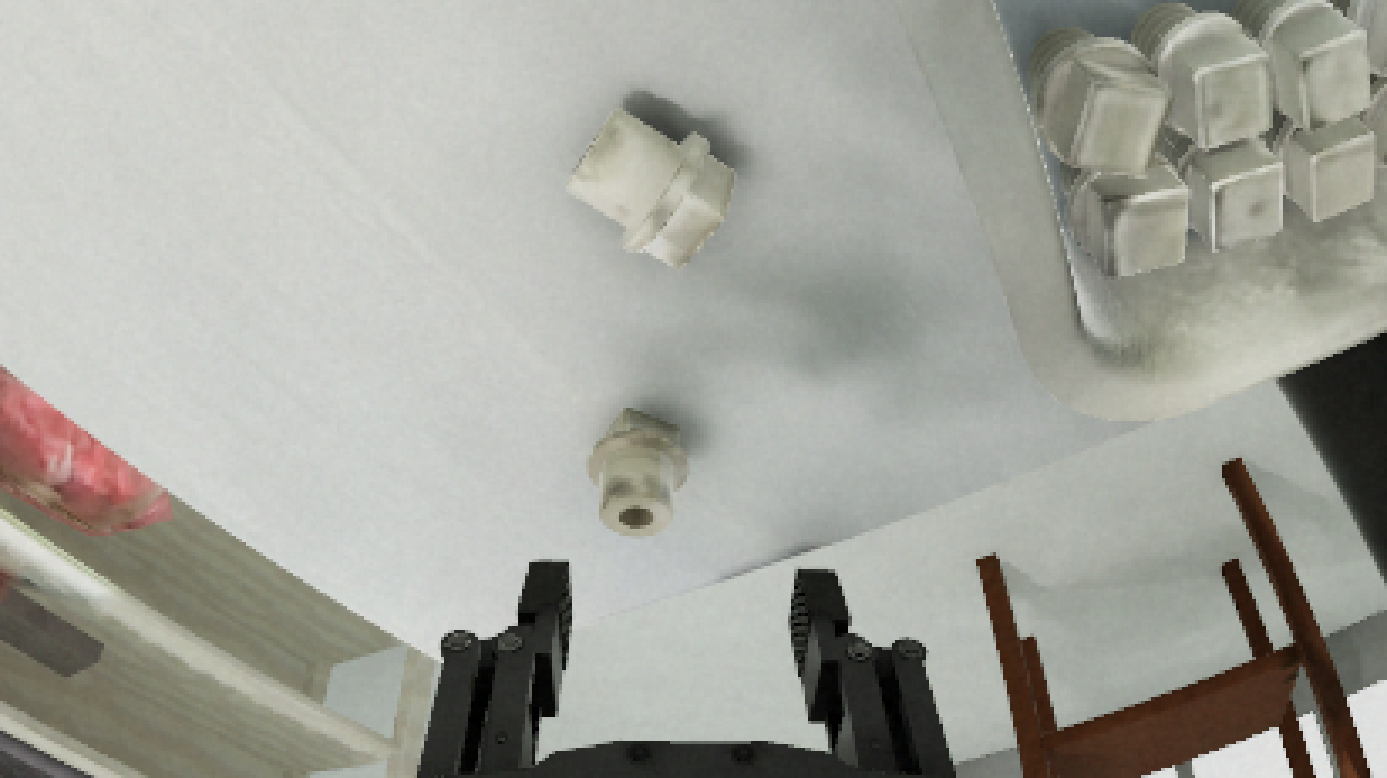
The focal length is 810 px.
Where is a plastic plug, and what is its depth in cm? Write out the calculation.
Position in the image: (631, 486)
Endpoints: (614, 531), (655, 418)
Size in pixels = sqrt((655 - 614)^2 + (531 - 418)^2) = 120 px
Physical size ≈ 3.2 cm
Distance = focal length * physical size / size in pixels = 810 * 3.2 / 120 = 21.6 cm
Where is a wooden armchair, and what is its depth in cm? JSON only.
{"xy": [1237, 715], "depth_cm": 110.2}
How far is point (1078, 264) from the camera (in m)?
0.153
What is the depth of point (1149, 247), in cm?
13.8
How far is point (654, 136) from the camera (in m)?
0.146
